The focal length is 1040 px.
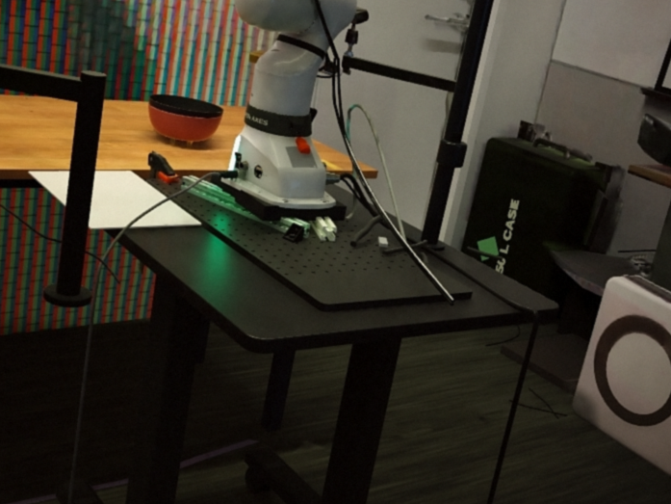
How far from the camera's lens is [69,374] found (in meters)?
2.773

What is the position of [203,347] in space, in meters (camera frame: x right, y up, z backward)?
(-0.379, -0.274, -2.975)

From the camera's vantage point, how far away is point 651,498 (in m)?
2.738

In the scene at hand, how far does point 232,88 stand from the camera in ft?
10.281

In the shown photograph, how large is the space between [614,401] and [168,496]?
1.638 metres

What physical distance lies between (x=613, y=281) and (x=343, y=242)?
4.745 ft

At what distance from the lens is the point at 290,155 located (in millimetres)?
1809

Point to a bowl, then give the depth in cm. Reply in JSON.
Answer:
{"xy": [177, 102], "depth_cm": 241.9}

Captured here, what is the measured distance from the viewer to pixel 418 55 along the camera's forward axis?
3.841m

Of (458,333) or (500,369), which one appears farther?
(458,333)

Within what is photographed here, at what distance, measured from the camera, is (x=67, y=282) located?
53.39 inches

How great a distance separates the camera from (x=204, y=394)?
9.225 feet

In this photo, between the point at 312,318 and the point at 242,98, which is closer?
the point at 312,318

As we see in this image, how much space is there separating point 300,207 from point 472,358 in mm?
1760

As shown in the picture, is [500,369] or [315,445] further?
[500,369]

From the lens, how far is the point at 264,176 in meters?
1.821

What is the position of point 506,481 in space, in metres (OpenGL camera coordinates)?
(0.442, -0.592, -2.677)

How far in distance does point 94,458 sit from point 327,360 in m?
0.953
